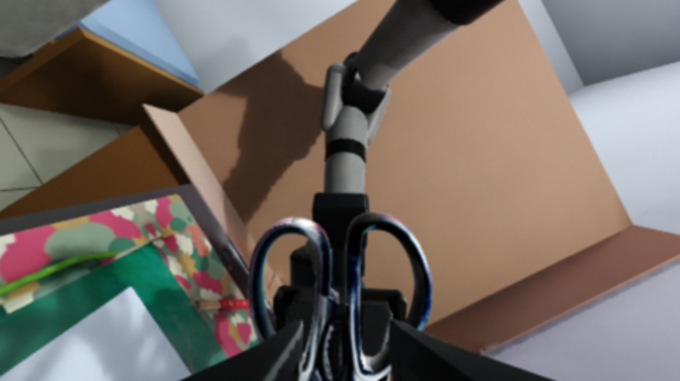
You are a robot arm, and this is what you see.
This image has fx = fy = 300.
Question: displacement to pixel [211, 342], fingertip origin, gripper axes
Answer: 6.0 inches to the left, then 6.9 inches down, then 9.8 inches forward.

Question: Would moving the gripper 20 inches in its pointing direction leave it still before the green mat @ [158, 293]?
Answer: Nope.

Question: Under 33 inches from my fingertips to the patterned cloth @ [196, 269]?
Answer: Yep.

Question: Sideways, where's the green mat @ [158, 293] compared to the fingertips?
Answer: 7.9 inches to the left.

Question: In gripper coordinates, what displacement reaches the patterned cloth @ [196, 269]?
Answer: 7.7 inches to the left, then 4.0 inches down, then 12.2 inches forward.

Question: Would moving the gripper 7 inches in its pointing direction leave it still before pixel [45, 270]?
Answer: Nope.

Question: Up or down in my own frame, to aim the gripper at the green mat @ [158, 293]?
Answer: Down.

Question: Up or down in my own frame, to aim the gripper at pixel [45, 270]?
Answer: Down.

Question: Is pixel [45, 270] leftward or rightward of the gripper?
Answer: Left.

